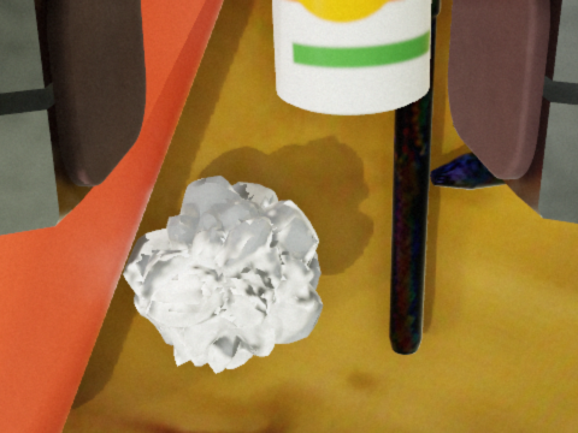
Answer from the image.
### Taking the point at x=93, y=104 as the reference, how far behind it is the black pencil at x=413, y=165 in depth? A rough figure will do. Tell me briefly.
Depth difference is 5 inches.

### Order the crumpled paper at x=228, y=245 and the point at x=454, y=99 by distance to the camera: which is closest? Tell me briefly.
The point at x=454, y=99, it seems.

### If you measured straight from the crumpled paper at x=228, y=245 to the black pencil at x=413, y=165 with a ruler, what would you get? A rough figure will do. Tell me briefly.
Somewhere around 2 inches.

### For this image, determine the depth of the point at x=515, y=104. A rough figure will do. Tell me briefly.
Maybe 5 inches.

